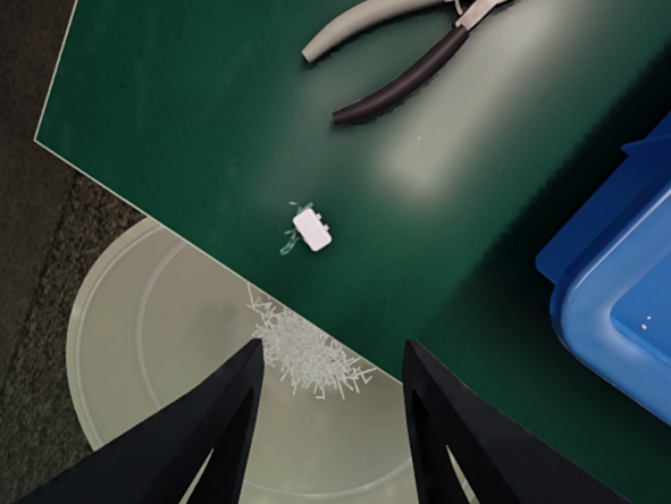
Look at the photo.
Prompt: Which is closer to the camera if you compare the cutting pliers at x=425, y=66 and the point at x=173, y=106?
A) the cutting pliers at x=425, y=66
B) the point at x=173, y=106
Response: A

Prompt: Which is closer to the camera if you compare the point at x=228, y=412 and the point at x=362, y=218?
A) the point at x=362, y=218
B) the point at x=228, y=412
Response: B

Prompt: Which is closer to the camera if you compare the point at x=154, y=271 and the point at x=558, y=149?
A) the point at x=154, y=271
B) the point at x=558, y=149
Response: B

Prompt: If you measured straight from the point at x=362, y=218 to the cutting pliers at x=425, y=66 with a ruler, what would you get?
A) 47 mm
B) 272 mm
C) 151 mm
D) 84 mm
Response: D

